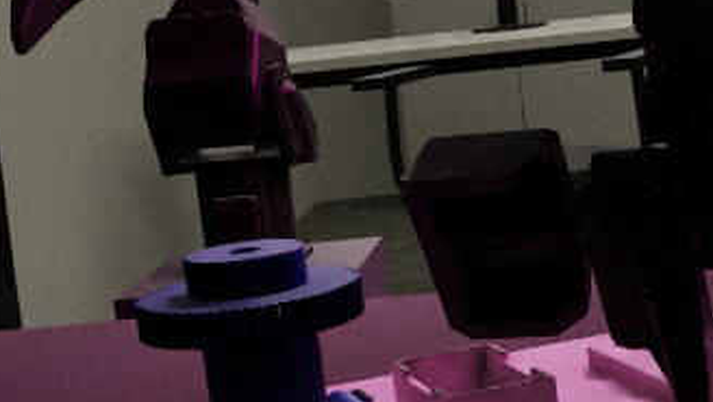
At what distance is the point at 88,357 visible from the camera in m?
0.853

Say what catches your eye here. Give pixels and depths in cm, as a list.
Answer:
- large blue disc [259,303]: 45.6 cm

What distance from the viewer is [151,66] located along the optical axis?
1023mm

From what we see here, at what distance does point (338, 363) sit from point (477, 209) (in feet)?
0.959

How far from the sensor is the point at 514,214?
48.3cm

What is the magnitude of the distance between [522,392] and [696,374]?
177mm

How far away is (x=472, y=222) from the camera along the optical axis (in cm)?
48.5

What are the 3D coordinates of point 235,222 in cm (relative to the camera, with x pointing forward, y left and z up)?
(103.2, 7.1, -1.3)

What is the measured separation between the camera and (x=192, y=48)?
1015 millimetres

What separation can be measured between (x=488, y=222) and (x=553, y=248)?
20 mm

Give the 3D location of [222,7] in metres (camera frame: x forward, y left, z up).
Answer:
(1.026, 0.078, 0.113)

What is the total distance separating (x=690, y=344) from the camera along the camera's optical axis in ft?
1.370

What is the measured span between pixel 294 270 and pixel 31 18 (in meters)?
0.261

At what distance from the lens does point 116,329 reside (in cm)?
91.6

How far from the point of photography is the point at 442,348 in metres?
0.773
